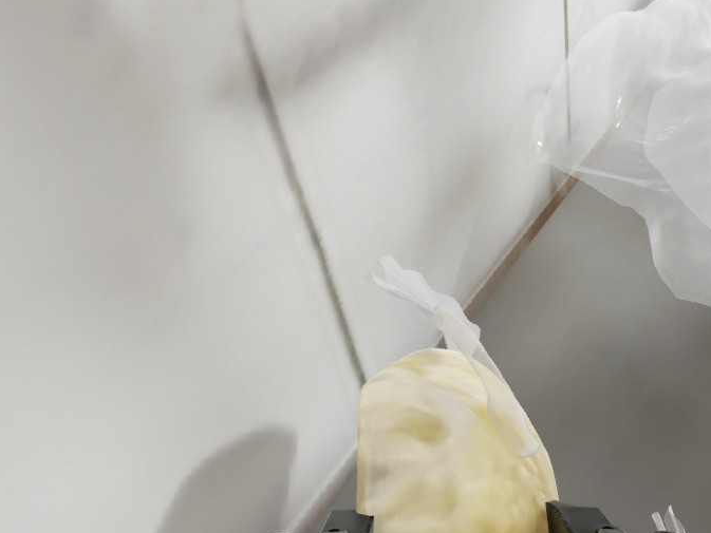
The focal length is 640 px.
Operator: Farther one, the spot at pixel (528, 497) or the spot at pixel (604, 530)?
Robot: spot at pixel (528, 497)
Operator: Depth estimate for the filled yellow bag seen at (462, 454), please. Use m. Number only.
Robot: 0.195
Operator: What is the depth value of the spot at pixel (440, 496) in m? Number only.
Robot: 0.186
